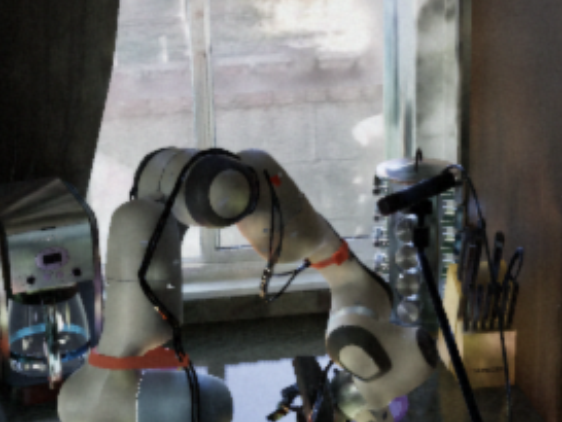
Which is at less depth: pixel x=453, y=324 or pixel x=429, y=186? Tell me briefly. Looks like pixel x=429, y=186.
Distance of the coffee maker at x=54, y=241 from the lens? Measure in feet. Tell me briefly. 9 feet, roughly.
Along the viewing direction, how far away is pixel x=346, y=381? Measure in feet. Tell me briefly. It's about 8 feet away.
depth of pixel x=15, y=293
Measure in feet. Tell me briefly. Roughly 10 feet.
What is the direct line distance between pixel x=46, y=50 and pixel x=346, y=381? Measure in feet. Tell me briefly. Estimated: 3 feet.
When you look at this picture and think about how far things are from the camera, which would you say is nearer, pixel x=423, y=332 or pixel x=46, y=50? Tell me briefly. The nearer one is pixel x=423, y=332.
